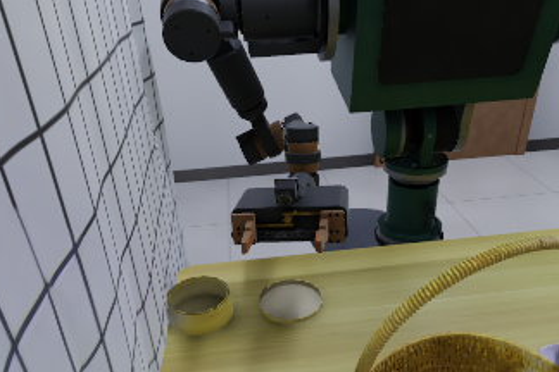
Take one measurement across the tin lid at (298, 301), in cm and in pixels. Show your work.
True span ≈ 9.8 cm
Endpoints: (259, 301), (322, 301)
Span in pixels = 322 - 259 = 63 px
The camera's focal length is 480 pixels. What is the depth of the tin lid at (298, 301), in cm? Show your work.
Distance = focal length × true span / span in pixels = 480 × 9.8 / 63 = 74.7 cm
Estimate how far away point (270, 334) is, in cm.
68.2
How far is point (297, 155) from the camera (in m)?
0.73
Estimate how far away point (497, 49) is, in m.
0.74
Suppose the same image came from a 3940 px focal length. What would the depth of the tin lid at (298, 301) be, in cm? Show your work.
Distance = focal length × true span / span in pixels = 3940 × 9.8 / 63 = 612.9 cm
